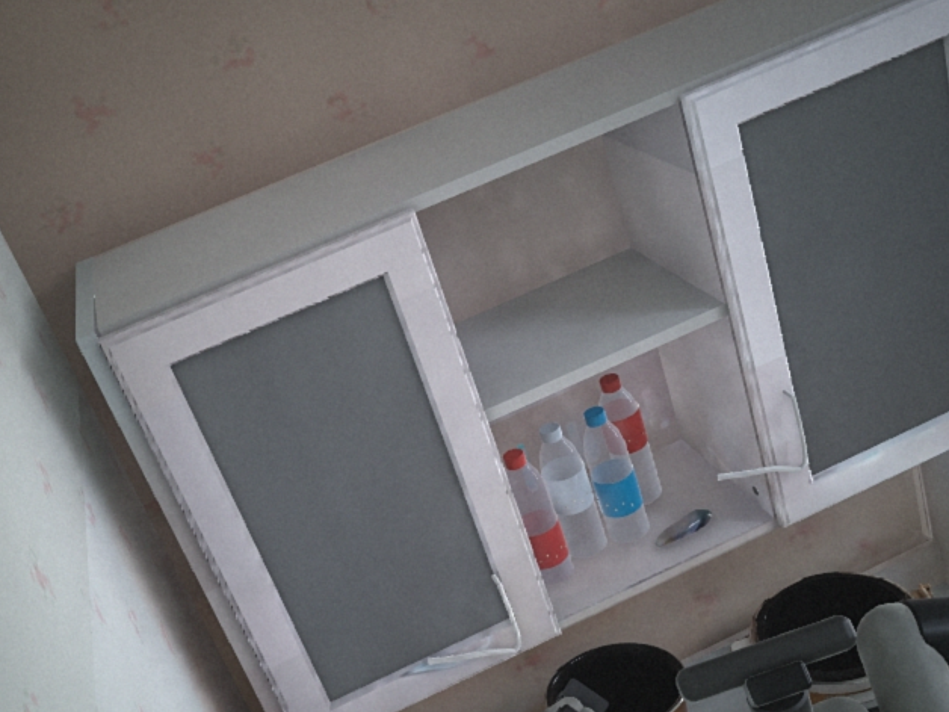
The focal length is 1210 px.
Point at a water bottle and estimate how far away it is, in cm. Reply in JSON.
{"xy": [623, 504], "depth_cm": 173.7}
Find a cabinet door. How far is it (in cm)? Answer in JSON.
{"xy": [355, 422], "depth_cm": 146.5}
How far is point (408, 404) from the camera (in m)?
1.476
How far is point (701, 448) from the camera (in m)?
1.895
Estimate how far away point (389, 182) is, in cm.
147.4
